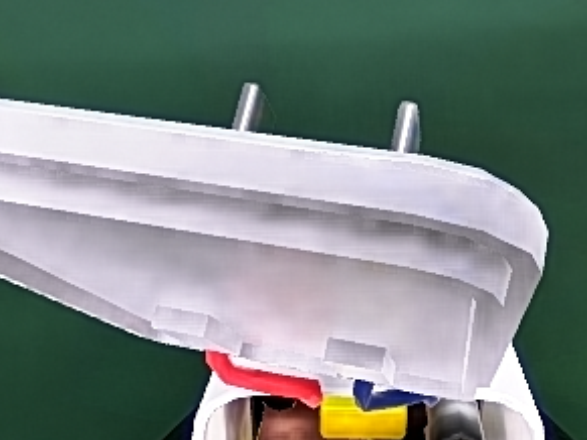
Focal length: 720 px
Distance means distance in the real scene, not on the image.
- line length pixel column 575, row 287 to pixel column 214, row 235: 101 millimetres
- line length pixel column 65, row 114 to pixel column 428, row 116: 83 millimetres
- line length pixel column 109, row 27 to pixel column 27, row 342: 57 millimetres
- front-most of pixel column 65, row 114, pixel column 109, row 27: pixel column 65, row 114
- shallower of pixel column 418, row 422 and pixel column 214, row 235: pixel column 214, row 235
- pixel column 428, row 116 distance from viewpoint: 102 millimetres
- pixel column 575, row 287 depth value: 111 millimetres
- pixel column 27, row 342 z-depth: 127 millimetres
